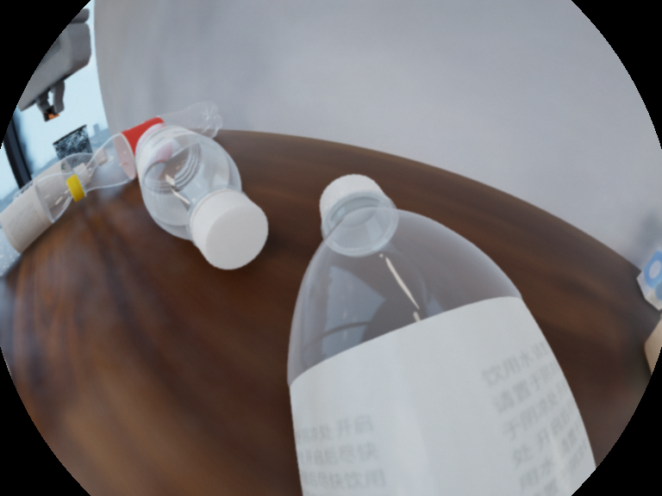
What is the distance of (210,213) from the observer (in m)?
0.080

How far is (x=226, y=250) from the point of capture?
0.287ft

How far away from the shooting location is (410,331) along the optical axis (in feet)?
0.101

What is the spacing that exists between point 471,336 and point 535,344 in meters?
0.014

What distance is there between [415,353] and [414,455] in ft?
0.046

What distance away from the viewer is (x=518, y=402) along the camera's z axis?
0.019 m

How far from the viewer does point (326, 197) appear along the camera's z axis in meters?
0.099

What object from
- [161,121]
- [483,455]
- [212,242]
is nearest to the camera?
[483,455]

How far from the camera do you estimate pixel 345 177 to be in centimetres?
10.0

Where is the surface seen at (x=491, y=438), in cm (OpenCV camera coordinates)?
(1.9, 2.3, 1.7)

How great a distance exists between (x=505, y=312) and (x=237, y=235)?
0.088 meters

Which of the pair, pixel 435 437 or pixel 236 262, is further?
pixel 236 262

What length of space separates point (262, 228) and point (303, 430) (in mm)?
79

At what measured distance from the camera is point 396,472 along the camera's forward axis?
0.061ft

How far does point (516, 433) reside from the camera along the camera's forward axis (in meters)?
0.016

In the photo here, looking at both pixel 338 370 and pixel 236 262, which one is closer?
pixel 338 370

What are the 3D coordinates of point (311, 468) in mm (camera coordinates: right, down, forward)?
(-3, 36, 27)

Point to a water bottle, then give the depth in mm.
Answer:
[202, 169], 97 mm
